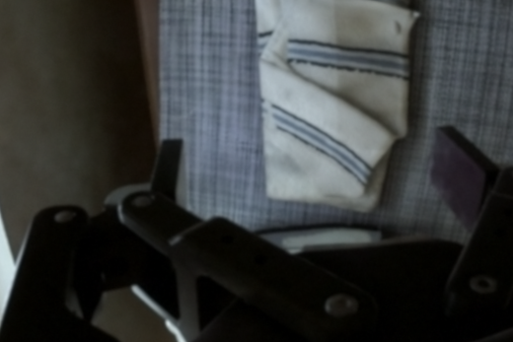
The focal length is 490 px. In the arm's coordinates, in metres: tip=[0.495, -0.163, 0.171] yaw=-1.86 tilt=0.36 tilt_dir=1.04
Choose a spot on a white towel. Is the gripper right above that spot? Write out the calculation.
White towel: at (335, 85)
Spot straight below the gripper: (345, 62)
Offset right in the picture ≈ -0.006 m
Offset up in the picture ≈ -0.016 m
Picture right, in the arm's axes = (cos(yaw), sin(yaw)) = (cos(-1.86), sin(-1.86)) = (-0.285, -0.958)
Picture up, in the arm's axes = (-sin(yaw), cos(yaw)) = (0.958, -0.285)
Move = offset right * picture right + offset up * picture up = -0.006 * (-0.285, -0.958) + (-0.016) * (0.958, -0.285) = (-0.014, 0.010) m
Target = tip + move = (0.495, -0.163) + (-0.014, 0.010) = (0.481, -0.153) m
Distance to move = sqrt((-0.014)^2 + 0.010^2) = 0.017 m
Lined up (within 0.02 m)? 0.017 < 0.02, so yes
